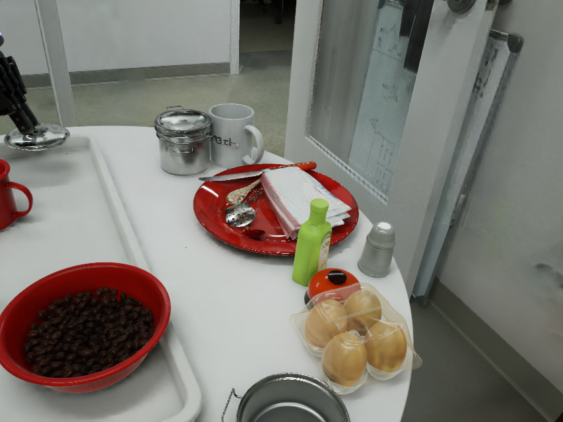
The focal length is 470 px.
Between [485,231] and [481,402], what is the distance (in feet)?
1.613

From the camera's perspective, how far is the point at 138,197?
75.6 cm

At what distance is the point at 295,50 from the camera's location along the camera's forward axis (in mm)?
1931

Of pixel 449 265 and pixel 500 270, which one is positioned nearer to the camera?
pixel 500 270

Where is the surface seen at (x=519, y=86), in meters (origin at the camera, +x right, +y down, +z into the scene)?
(0.613, -0.322, 1.211)

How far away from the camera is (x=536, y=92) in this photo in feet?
3.850

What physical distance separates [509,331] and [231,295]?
3.665ft

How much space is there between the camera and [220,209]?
2.397ft

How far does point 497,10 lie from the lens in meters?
1.228

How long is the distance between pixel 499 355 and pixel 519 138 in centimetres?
66.0

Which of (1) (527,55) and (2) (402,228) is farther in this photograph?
(2) (402,228)

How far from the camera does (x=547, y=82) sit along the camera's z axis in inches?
44.99

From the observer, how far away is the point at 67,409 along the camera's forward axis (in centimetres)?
43.1

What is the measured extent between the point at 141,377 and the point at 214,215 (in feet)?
0.941

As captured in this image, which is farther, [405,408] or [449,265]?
[449,265]

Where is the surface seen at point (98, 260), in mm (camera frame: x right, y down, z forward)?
(-243, 65, 611)

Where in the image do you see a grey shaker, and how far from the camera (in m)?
(377, 252), 0.610 m

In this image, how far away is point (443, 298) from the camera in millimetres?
1611
